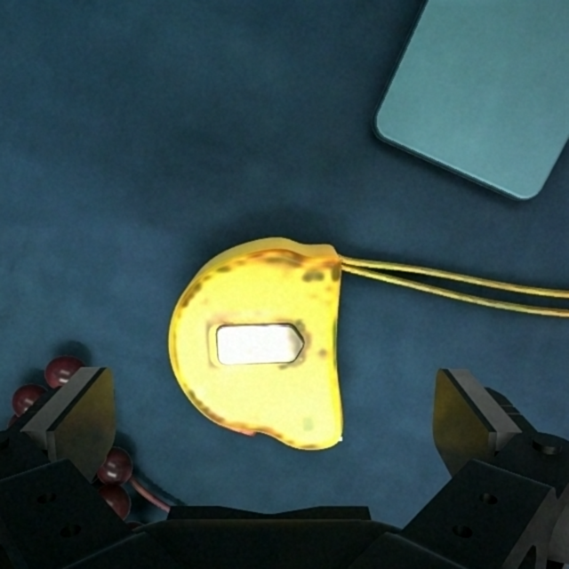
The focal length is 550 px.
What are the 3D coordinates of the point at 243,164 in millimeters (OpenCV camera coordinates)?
(-16, -48, 219)

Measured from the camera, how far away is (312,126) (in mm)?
216

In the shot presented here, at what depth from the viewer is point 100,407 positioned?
136mm

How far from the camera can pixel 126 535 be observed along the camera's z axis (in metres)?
0.069

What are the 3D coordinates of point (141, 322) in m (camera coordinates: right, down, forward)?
(-0.060, 0.016, 0.233)

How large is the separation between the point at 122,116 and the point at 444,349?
0.163m

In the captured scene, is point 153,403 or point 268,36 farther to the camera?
point 153,403

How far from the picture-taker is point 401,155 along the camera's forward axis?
8.59 inches

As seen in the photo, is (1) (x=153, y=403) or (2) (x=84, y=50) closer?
(2) (x=84, y=50)

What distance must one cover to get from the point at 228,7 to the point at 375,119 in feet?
0.226

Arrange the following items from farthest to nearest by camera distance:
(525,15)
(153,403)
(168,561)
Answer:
(153,403) > (525,15) > (168,561)

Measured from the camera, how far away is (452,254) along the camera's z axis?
22.7 centimetres

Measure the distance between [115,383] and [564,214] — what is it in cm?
20.1

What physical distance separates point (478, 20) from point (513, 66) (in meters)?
0.021

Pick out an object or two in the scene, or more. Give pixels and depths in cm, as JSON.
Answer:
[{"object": "yellow tape measure", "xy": [277, 364], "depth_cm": 20.2}]

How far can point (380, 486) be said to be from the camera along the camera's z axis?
0.252 metres

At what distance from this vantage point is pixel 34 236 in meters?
0.225

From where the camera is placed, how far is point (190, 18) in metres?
0.206
